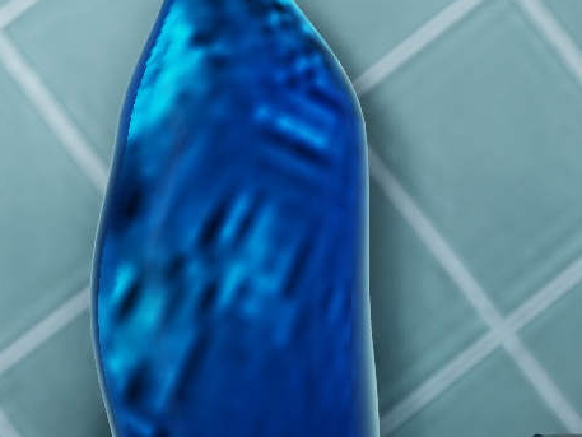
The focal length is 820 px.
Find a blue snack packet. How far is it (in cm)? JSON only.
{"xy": [236, 167], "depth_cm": 10.2}
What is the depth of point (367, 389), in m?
0.112
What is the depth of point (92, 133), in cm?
14.0
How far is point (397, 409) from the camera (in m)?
0.137
